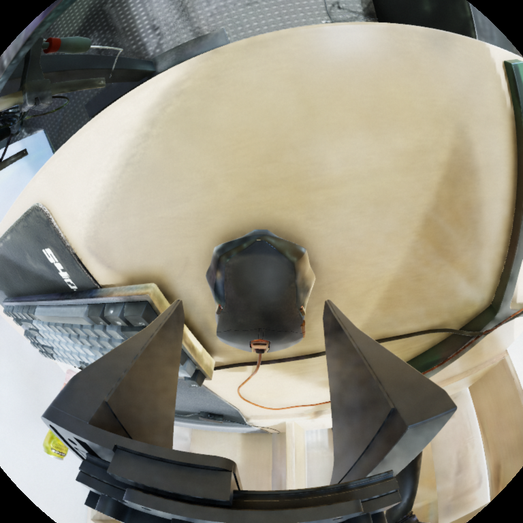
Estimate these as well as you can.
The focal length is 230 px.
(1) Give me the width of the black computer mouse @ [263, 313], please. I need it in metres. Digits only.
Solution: 0.062
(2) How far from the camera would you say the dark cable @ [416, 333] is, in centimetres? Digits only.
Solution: 20.3
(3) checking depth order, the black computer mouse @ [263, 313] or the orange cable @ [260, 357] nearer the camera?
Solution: black computer mouse
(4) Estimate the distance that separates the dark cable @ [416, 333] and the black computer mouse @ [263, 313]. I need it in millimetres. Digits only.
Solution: 194
